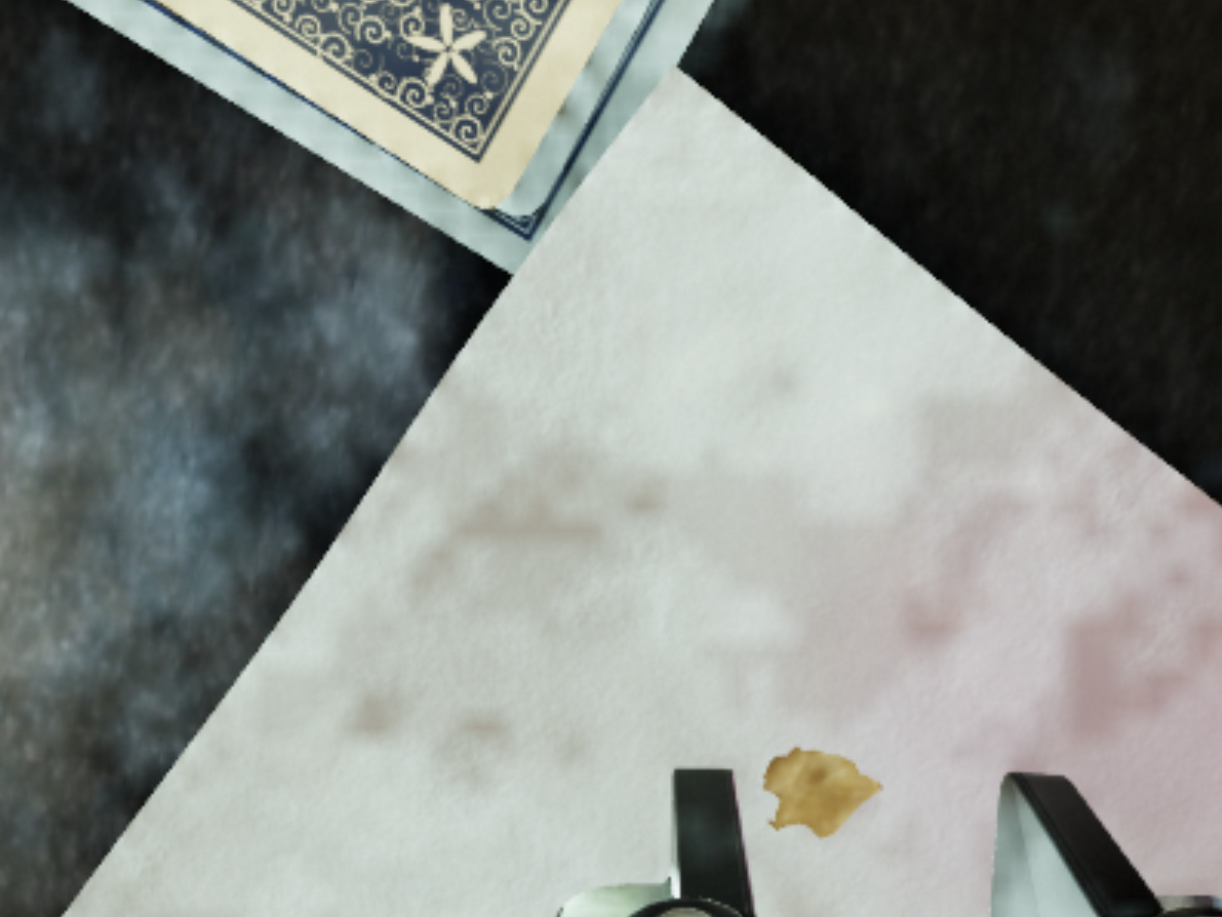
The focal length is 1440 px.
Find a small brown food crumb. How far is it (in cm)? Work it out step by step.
Position in the image: (811, 804)
Edges: (763, 782), (861, 803)
Apparent span = √((861 − 763)² + (803 − 782)²) = 100 px
Real span ≈ 1.4 cm
Distance from the camera = focal length × real span ÷ apparent span = 1440 × 1.4 ÷ 100 = 20.2 cm
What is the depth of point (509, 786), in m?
0.201
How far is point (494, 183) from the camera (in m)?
0.173
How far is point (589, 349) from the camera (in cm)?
17.6
